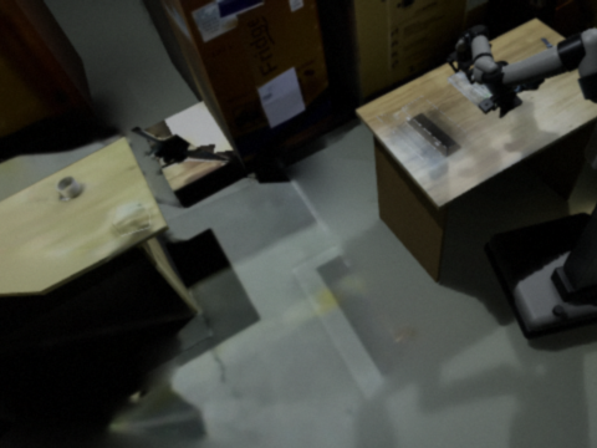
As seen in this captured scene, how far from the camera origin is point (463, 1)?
9.075ft

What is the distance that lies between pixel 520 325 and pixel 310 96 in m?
1.52

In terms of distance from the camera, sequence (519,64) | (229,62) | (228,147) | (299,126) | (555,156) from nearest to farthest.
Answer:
1. (519,64)
2. (229,62)
3. (555,156)
4. (299,126)
5. (228,147)

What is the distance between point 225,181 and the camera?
3.06 m

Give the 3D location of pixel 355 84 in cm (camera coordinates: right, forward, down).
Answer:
(32.9, 302.0, -81.9)

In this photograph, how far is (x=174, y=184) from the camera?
2970 millimetres

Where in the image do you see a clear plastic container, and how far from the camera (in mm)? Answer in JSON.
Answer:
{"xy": [424, 117], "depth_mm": 2105}

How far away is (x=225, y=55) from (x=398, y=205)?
105.2 centimetres

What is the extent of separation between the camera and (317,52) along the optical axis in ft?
8.39

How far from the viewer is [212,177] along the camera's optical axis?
9.787ft

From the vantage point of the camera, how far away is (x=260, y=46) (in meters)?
2.38

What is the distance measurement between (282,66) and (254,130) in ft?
1.26

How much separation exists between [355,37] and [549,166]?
1.18 m

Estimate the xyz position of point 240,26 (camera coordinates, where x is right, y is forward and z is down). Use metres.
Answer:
(-0.254, 2.258, -0.864)

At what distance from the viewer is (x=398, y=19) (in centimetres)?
266.2

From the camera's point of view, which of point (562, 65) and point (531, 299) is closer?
point (562, 65)

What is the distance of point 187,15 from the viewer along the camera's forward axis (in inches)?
83.24

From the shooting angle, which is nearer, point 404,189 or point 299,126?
point 404,189
